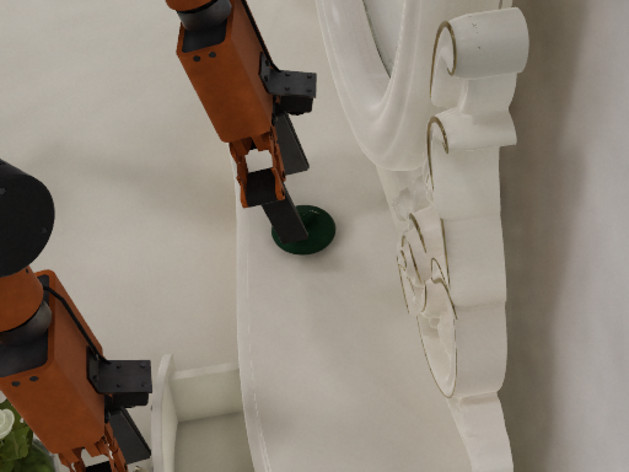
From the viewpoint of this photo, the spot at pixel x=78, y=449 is twenty-eight inches away.
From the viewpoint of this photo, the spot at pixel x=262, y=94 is thirty inches away.
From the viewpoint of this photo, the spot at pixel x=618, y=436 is twenty-four inches away.
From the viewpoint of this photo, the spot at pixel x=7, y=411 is twenty-nine inches away.
